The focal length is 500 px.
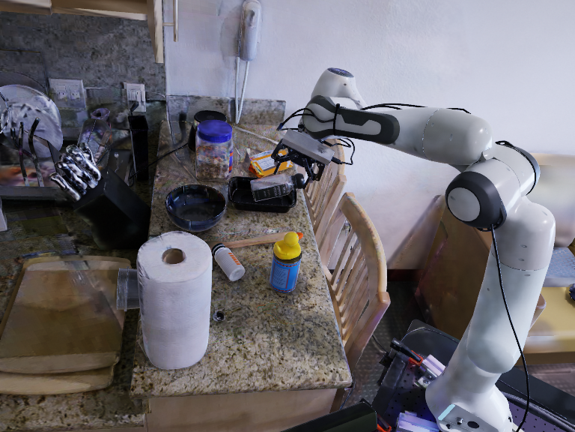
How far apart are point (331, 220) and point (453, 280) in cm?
94.0

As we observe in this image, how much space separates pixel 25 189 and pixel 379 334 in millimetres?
1709

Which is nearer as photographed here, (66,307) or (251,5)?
(66,307)

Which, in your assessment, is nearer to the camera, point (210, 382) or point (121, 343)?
point (210, 382)

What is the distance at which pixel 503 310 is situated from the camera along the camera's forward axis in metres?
1.00

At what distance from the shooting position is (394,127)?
1.02 metres

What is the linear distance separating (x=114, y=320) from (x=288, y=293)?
0.46m

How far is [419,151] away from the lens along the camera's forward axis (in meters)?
1.02

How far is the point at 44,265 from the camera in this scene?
1.42 metres

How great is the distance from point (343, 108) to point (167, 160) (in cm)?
85.6

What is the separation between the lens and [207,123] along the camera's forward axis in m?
1.65

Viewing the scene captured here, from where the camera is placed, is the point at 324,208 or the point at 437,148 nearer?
the point at 437,148

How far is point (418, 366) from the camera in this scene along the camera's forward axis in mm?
1464

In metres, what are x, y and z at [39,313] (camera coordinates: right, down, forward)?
(-0.641, 0.250, 1.289)

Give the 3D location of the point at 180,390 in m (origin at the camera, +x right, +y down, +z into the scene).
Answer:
(-0.234, 0.380, 1.088)

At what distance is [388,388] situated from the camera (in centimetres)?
141.1

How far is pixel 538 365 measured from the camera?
245.6 cm
